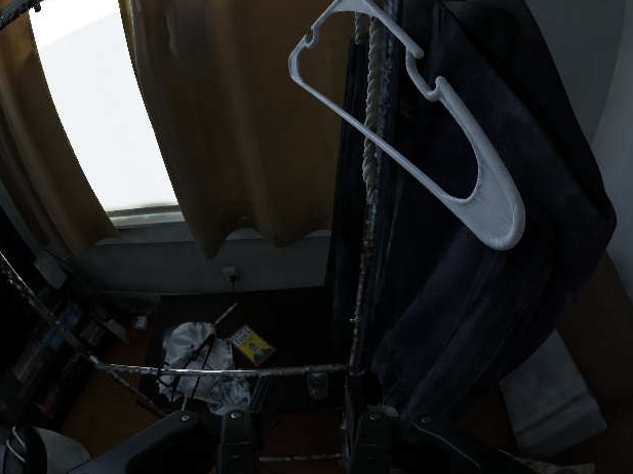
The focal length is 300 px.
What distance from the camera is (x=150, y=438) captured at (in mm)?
75

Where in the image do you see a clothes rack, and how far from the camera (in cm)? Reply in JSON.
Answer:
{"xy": [377, 212], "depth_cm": 35.2}

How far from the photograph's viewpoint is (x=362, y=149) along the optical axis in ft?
1.29

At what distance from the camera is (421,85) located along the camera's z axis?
0.17 m

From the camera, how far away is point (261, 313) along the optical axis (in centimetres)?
126.1

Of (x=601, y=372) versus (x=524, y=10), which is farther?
(x=601, y=372)

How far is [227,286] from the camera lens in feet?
5.50

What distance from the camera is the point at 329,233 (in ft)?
4.41

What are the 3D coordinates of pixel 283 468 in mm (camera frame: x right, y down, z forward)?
(-154, 1071, 1119)

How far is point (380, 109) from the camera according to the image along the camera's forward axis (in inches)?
10.59

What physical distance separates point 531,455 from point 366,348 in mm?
750

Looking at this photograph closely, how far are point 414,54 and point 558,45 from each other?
1.22 m

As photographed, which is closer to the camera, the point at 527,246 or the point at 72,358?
the point at 527,246

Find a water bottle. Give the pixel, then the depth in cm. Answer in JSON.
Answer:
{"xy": [318, 384], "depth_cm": 86.6}

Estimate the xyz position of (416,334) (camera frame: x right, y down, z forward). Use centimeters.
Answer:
(11.8, 11.7, 33.6)

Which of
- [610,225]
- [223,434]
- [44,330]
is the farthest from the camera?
[44,330]

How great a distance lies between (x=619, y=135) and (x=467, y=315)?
146.5 cm

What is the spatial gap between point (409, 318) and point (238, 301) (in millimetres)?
1089

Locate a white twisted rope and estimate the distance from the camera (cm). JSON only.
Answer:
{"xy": [372, 109], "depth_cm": 25.5}

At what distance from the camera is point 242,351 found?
1.10m

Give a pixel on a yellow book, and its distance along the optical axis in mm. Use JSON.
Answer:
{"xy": [261, 347], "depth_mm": 1119}
